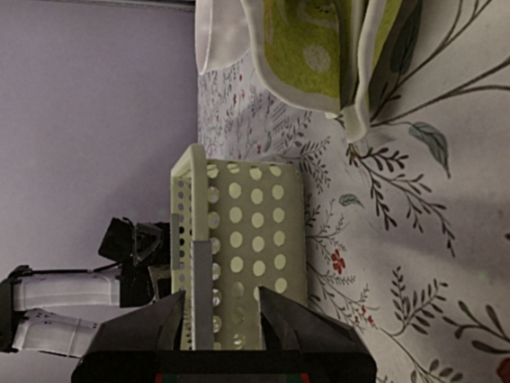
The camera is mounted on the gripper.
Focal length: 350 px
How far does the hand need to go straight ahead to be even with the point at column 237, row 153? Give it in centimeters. 28.4
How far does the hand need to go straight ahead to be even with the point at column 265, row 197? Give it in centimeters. 6.2
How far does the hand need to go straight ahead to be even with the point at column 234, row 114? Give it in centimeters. 31.2
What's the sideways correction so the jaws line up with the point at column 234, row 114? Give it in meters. right: 0.019
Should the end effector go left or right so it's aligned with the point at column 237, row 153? right
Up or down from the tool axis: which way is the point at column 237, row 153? up
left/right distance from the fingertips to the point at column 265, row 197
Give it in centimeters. right: 3.0
